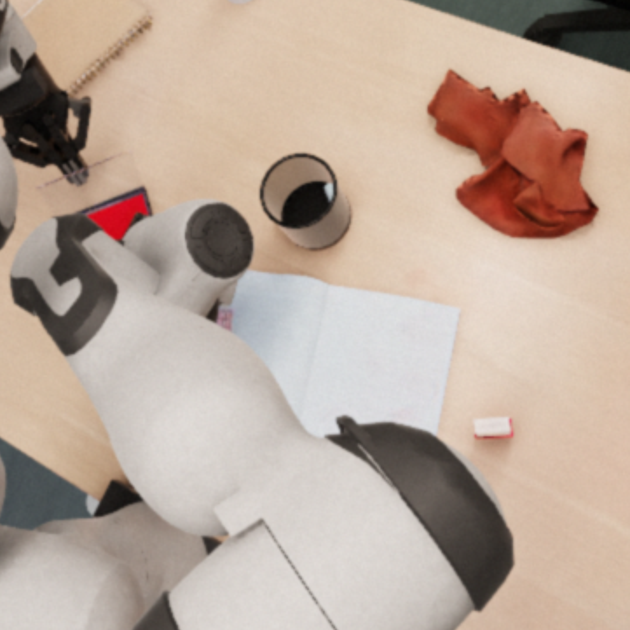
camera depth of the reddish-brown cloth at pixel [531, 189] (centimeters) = 96.5
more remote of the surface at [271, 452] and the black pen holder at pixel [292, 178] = black pen holder at pixel [292, 178]
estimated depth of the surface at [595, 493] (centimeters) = 93.7
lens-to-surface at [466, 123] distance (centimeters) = 101.4
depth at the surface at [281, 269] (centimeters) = 105.0
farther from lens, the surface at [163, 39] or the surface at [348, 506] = surface at [163, 39]
